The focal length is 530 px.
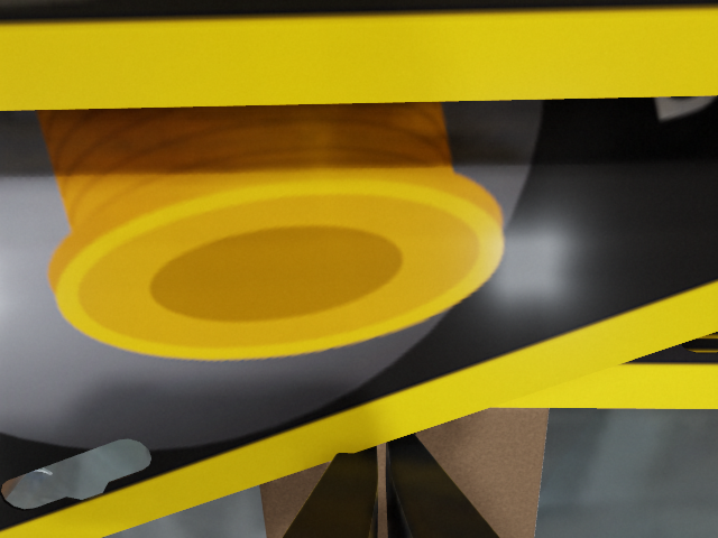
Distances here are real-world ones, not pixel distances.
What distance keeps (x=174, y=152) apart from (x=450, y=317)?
0.041m

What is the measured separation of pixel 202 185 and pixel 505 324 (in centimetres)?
4.4

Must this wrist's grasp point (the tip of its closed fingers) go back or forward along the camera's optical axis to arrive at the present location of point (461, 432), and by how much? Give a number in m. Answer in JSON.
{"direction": "forward", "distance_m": 0.439}

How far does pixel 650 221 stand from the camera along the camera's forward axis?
0.066m

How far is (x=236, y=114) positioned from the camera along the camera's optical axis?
0.203ft

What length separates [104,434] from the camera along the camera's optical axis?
0.260ft

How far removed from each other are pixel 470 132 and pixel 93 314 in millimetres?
55

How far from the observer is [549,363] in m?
0.074

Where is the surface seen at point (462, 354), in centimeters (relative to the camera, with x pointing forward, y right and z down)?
(7.3, 1.4, 1.2)

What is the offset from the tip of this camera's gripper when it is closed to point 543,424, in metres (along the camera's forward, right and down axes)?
(0.435, 0.181, 0.123)

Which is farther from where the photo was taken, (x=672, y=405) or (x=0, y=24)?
(x=672, y=405)

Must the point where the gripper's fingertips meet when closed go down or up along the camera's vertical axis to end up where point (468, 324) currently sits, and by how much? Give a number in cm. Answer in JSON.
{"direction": "up", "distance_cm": 2.5}

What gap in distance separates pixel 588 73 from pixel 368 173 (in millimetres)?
26

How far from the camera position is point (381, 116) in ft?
0.203

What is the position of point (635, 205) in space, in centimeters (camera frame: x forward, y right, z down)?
(6.5, 3.4, -0.8)

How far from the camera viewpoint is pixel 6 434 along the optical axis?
0.079 metres

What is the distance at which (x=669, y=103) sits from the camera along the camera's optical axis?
61 mm

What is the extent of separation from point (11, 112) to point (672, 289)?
85 millimetres

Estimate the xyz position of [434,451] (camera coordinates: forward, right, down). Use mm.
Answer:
(540, 78, 187)

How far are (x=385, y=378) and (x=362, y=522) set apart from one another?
0.063 feet

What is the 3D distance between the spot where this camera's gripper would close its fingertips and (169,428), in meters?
0.035

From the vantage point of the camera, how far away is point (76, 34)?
0.048 meters

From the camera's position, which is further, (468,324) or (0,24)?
(468,324)

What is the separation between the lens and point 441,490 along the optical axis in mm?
70
